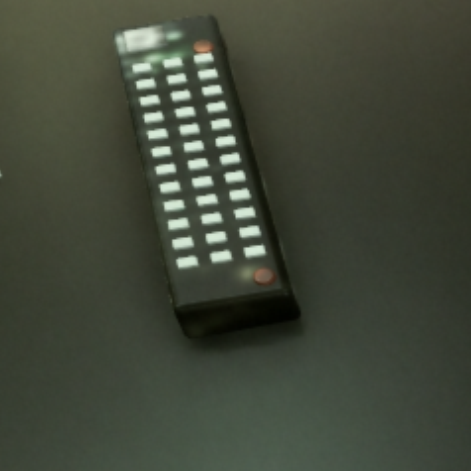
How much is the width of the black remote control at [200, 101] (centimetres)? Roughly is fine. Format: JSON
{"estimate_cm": 5}
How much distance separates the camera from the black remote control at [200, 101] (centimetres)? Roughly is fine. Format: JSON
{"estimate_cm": 81}
